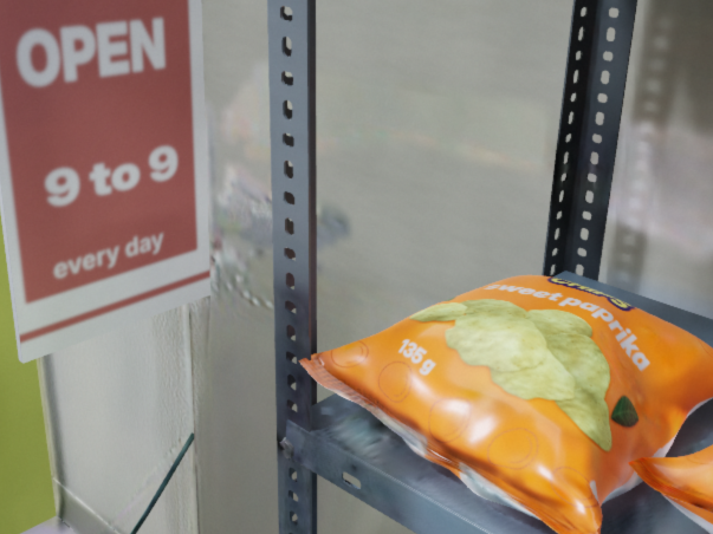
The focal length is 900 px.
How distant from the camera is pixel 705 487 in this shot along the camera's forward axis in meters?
0.480

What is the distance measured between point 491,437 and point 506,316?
9.2 centimetres

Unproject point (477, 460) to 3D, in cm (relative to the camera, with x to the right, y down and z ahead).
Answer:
(7.1, 11.4, 53.5)

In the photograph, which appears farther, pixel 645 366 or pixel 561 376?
pixel 645 366

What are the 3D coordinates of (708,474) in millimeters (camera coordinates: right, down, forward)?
(187, 110, 483)

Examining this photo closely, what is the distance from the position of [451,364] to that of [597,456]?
0.106m

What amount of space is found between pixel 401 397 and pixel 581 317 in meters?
0.134

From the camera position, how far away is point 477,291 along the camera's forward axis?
0.656 meters

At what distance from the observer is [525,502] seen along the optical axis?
51.4 cm

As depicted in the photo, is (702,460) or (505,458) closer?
(702,460)

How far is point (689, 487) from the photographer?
0.481 m

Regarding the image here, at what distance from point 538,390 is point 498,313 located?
0.069 metres

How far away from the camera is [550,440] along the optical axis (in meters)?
0.516

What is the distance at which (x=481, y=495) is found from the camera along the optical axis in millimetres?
550

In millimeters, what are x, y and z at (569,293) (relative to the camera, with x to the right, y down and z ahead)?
(151, 19, 641)

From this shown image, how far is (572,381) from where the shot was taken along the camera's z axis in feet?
1.829

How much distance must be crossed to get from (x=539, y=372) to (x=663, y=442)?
11.4 cm

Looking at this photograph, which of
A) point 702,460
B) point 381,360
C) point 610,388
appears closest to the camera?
point 702,460

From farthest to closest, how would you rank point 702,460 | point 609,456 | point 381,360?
1. point 381,360
2. point 609,456
3. point 702,460

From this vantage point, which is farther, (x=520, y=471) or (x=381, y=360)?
(x=381, y=360)

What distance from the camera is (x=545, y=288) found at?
650mm

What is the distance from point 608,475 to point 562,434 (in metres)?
0.035

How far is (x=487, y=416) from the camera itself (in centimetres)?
54.3
